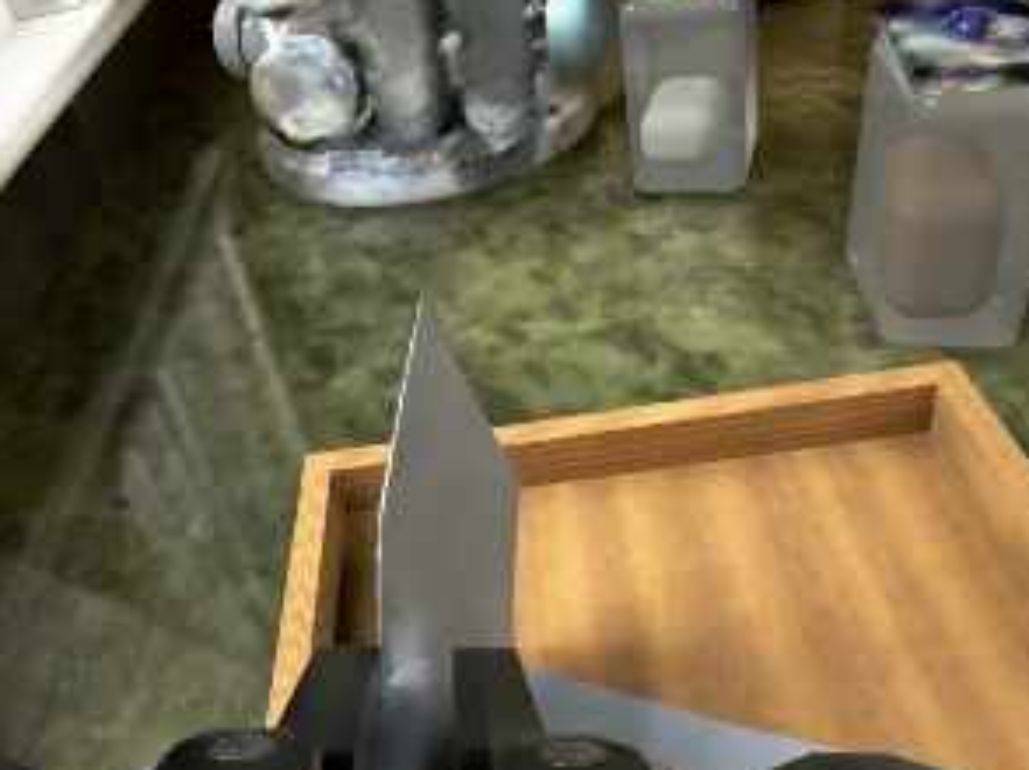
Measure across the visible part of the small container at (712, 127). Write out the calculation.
Actual size ≈ 5.2 cm
Edge pixels: (623, 73), (756, 73)
Size in pixels = 756 - 623 = 133 px
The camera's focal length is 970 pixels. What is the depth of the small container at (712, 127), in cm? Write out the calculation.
Distance = focal length * actual size / size in pixels = 970 * 5.2 / 133 = 37.9 cm
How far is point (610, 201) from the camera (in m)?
0.414
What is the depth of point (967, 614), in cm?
21.8
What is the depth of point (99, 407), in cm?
36.1
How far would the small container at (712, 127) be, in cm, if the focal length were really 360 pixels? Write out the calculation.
Distance = focal length * actual size / size in pixels = 360 * 5.2 / 133 = 14.1 cm
